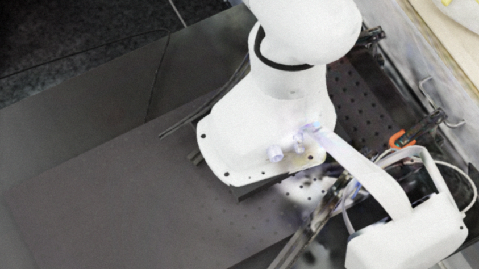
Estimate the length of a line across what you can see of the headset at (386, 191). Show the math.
Actual span ≈ 16.2 cm
Edges: (342, 213), (437, 167)
Apparent span = √((437 − 342)² + (213 − 167)²) = 106 px
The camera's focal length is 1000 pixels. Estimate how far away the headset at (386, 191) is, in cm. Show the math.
Distance = focal length × actual span ÷ apparent span = 1000 × 16.2 ÷ 106 = 152.8 cm
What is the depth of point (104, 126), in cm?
166.5
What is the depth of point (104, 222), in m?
1.558
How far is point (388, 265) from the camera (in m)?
1.420
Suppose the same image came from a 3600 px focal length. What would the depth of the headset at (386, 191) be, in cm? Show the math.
Distance = focal length × actual span ÷ apparent span = 3600 × 16.2 ÷ 106 = 550.2 cm
